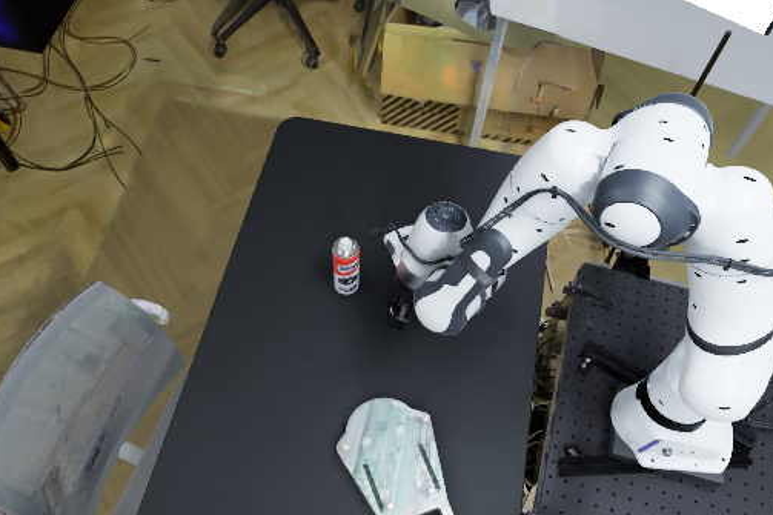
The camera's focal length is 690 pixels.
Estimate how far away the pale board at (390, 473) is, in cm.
127.7
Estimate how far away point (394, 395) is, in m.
1.364
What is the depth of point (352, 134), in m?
1.683
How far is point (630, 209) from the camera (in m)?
0.765
